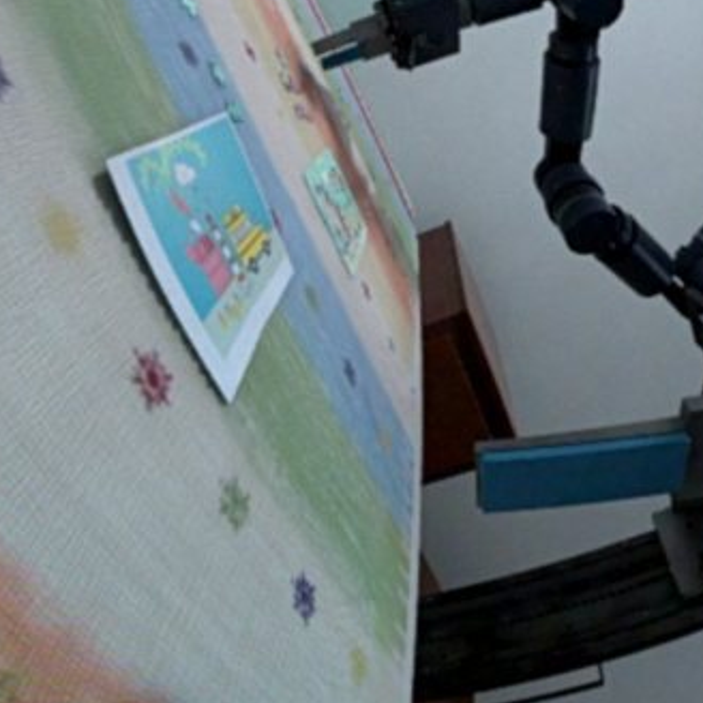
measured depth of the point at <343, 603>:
285 mm.
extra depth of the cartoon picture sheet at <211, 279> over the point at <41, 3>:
71 mm.
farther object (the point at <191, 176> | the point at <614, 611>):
The point at <614, 611>.
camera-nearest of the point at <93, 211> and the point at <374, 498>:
The point at <93, 211>.
